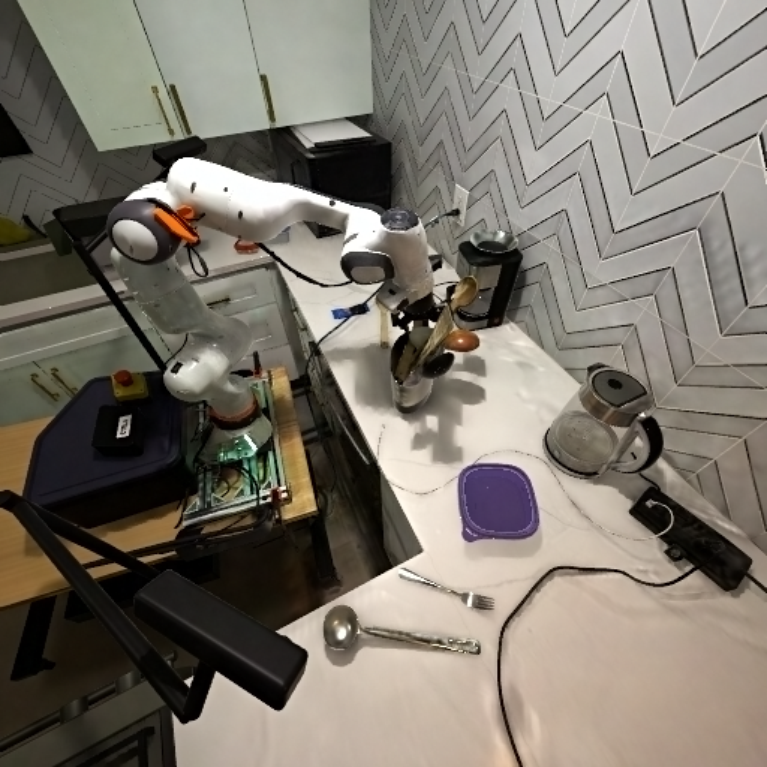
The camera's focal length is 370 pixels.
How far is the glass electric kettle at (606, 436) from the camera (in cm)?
82.7
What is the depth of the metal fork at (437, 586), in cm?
68.5
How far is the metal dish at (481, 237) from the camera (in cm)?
106.1
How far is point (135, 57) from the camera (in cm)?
122.4
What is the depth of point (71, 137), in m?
1.521
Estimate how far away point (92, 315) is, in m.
1.442
